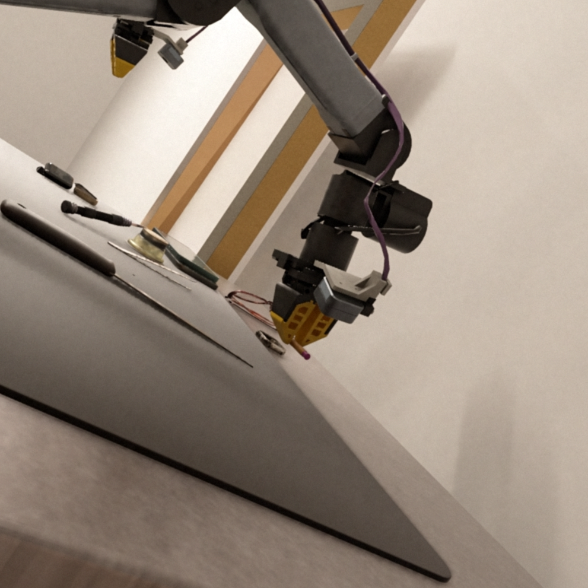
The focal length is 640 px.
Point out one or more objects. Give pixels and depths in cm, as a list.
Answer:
- red framed eyeglasses (247, 296): 100.2 cm
- dark rounded rectangular slab (198, 277): 96.0 cm
- round stepped container (151, 241): 85.8 cm
- black screwdriver (109, 218): 81.0 cm

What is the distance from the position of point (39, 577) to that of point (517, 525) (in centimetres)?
57.3

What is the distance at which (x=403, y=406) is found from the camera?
88.7cm

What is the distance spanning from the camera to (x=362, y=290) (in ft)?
2.172

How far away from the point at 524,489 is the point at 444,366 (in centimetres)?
21.8

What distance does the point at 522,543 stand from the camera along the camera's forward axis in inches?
25.58

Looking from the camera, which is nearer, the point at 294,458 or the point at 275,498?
the point at 275,498

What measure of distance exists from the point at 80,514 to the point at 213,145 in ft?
5.398

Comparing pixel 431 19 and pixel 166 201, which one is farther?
pixel 166 201

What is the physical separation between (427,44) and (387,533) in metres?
1.226

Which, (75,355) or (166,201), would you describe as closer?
(75,355)

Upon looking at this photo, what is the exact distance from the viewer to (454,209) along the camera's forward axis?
102.2cm

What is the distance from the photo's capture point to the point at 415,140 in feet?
4.031

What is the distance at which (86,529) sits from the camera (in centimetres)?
22.3

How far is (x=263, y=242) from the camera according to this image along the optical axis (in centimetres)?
155.2

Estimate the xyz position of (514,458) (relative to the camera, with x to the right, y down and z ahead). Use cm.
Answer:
(24.4, 18.2, 70.7)

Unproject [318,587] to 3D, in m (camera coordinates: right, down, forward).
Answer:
(0.011, 0.135, 0.294)

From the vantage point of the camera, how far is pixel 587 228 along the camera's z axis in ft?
2.593
